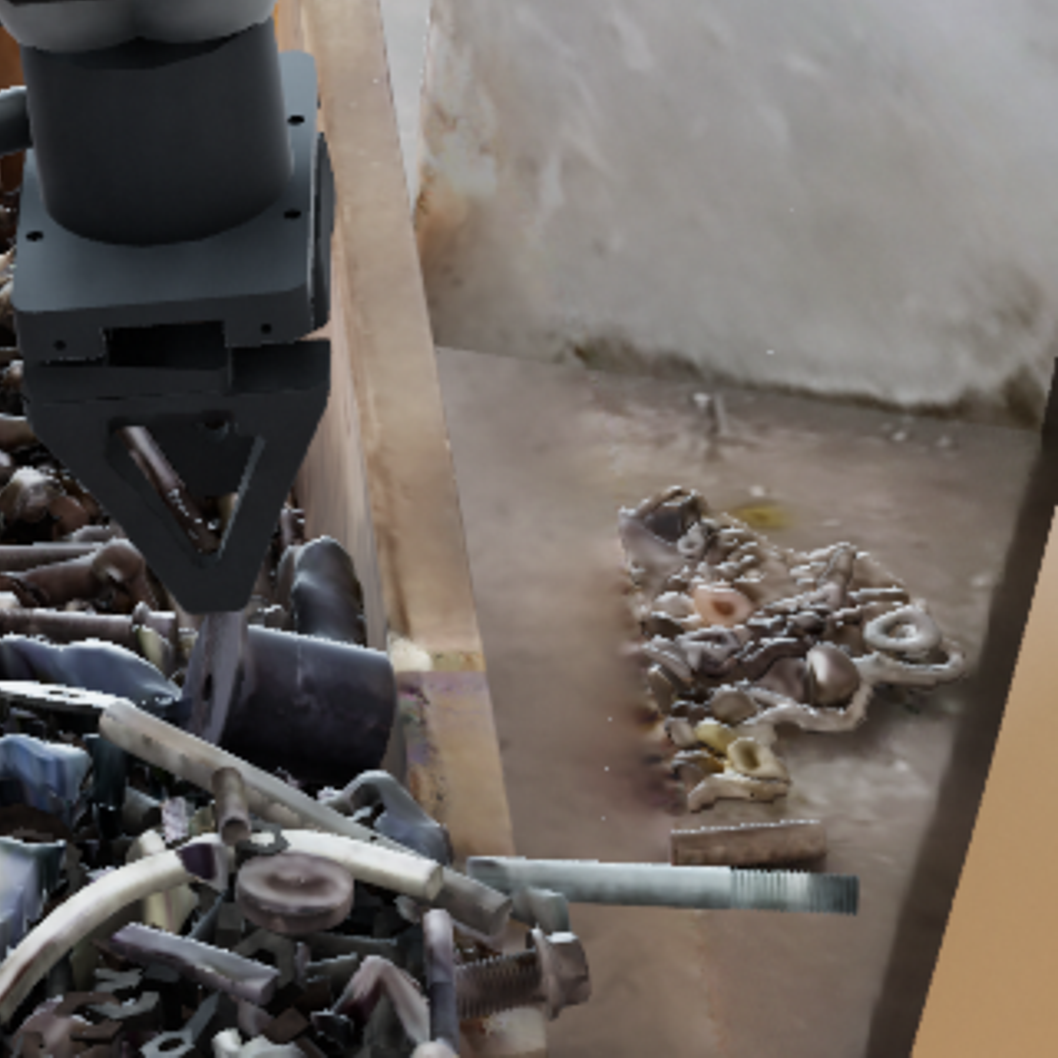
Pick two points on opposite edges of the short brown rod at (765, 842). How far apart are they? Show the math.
True size ~ 4.6 cm
Endpoints: (667, 851), (826, 838)
Apparent size = sqrt((826 - 667)**2 + (851 - 838)**2) = 160 px
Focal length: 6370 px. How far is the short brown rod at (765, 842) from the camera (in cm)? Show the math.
Depth = focal length * true size / apparent size = 6370 * 4.6 / 160 = 183.1 cm
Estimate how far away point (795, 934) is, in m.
1.807
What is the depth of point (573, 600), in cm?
193.4
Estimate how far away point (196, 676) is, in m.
1.586
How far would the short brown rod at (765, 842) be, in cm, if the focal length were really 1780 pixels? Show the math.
Depth = focal length * true size / apparent size = 1780 * 4.6 / 160 = 51.2 cm
